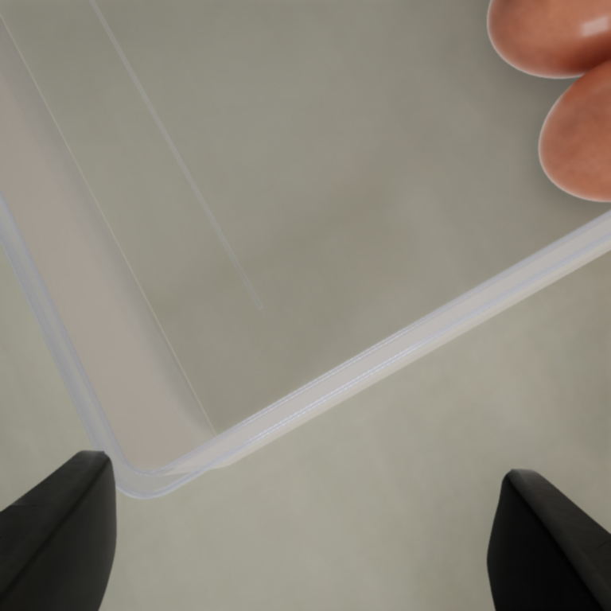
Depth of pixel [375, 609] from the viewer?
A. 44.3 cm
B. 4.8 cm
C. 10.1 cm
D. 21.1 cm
D.

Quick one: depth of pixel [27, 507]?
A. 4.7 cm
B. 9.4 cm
B.

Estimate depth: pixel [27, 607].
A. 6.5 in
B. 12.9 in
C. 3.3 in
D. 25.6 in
C.

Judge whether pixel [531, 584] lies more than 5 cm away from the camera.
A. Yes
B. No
A.

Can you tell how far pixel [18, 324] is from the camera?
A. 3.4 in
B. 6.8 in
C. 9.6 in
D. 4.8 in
C.

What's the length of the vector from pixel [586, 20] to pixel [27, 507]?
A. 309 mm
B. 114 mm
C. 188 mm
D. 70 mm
C.

